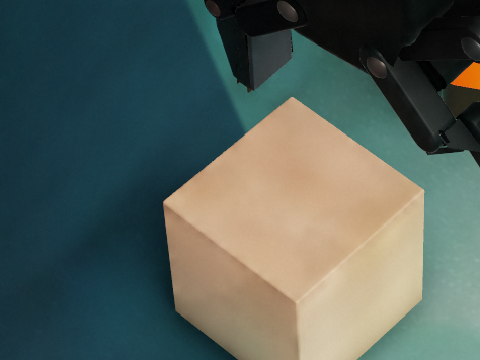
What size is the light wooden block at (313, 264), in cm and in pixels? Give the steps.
True size: about 8.3 cm
Edge pixels: (215, 158), (380, 337)
Size in pixels = sqrt((380 - 215)^2 + (337 - 158)^2) = 243 px
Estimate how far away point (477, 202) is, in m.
0.896
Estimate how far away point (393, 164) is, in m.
0.904
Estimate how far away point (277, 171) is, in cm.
82.2
